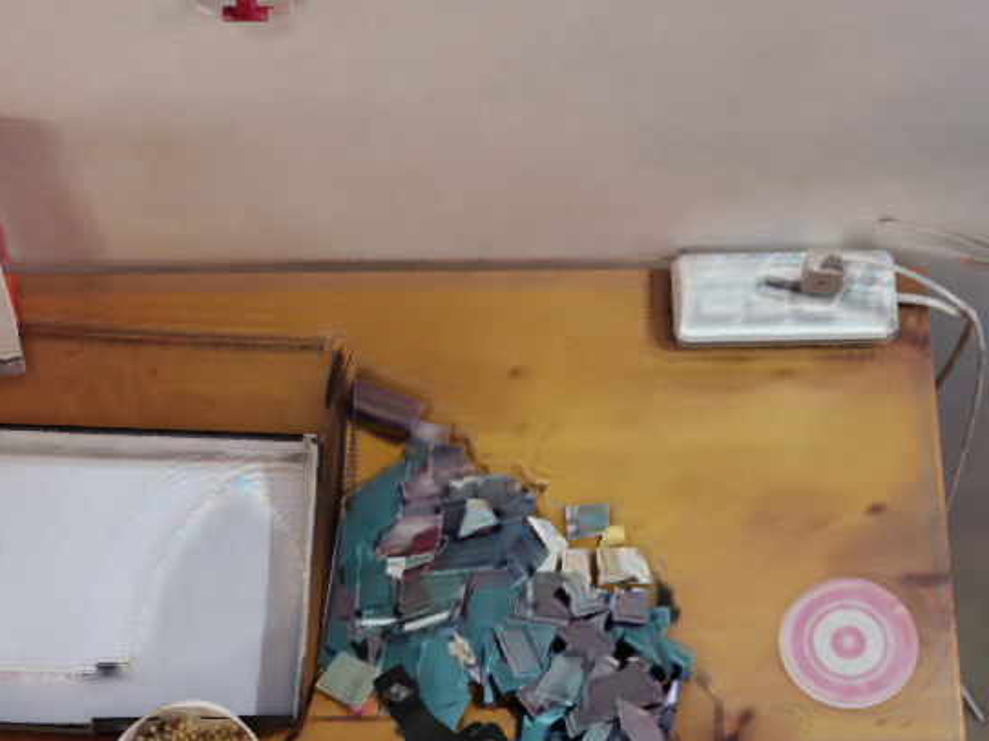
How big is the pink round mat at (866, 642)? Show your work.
Physical size: about 10.7 cm
Endpoints: (779, 642), (917, 642)
Size in pixels = 917 - 779 = 138 px
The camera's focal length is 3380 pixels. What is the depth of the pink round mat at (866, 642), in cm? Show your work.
Distance = focal length * physical size / size in pixels = 3380 * 10.7 / 138 = 262.1 cm
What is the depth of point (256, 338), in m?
2.73
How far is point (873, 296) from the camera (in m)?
2.69
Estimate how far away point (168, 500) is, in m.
2.68
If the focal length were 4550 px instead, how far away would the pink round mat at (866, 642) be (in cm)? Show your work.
Distance = focal length * physical size / size in pixels = 4550 * 10.7 / 138 = 352.8 cm
